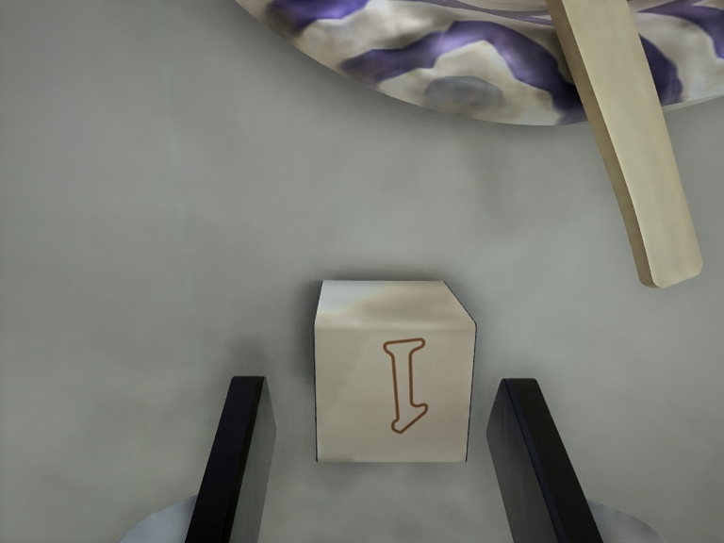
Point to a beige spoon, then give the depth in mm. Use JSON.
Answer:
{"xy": [638, 153], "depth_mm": 61}

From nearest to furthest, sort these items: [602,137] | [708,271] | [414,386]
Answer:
1. [602,137]
2. [414,386]
3. [708,271]

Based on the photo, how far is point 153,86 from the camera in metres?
0.098

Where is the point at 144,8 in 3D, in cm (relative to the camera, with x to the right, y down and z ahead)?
(-4.7, -5.7, 9.4)

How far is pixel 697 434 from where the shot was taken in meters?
0.122

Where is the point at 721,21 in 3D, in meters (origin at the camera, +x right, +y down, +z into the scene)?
(0.052, -0.036, 0.064)

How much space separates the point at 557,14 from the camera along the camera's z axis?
0.062 m

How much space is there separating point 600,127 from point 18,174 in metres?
0.121

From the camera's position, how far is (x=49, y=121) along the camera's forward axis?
100 mm

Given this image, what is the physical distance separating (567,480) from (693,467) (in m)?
0.083

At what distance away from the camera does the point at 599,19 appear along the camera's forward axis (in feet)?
0.202

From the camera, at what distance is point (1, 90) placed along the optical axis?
0.322 ft

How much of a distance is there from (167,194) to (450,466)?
104 mm

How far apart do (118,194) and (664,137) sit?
0.109 meters

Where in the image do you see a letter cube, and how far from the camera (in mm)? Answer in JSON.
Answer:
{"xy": [401, 377], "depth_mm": 83}

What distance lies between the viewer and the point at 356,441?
86mm

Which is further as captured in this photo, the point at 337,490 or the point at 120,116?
the point at 337,490

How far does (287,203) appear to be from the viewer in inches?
4.14
